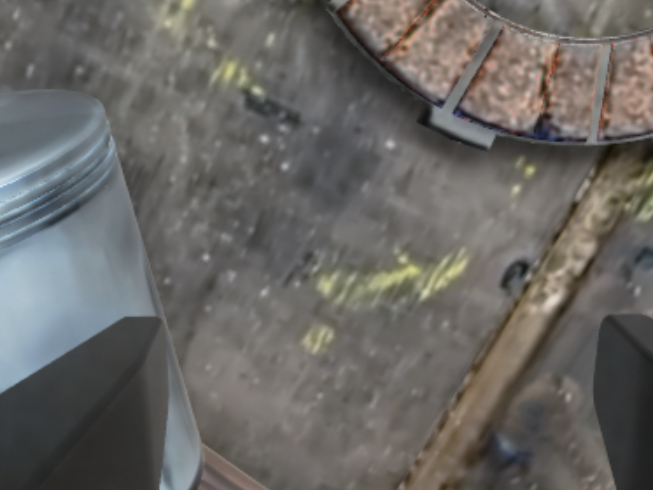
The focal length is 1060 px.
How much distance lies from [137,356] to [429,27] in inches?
4.09

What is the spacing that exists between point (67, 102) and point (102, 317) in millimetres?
37

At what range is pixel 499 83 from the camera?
0.607 feet

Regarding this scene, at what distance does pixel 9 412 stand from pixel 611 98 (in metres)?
0.135

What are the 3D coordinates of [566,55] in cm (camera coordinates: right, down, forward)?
(4.1, -3.3, 18.3)

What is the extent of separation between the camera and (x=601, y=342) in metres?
0.110

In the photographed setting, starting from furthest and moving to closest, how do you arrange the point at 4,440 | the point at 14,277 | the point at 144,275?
the point at 144,275 → the point at 14,277 → the point at 4,440

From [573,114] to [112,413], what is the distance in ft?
0.407

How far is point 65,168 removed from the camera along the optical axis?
5.88 inches

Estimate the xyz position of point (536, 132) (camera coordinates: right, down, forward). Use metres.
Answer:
(0.037, -0.020, 0.189)

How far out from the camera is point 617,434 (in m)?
0.105

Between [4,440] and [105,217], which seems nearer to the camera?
[4,440]

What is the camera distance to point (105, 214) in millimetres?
158

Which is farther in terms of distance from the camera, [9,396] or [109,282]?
[109,282]

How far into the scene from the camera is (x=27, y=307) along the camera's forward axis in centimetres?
14.7

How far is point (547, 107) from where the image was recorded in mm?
187

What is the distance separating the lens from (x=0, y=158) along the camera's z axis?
5.87 inches
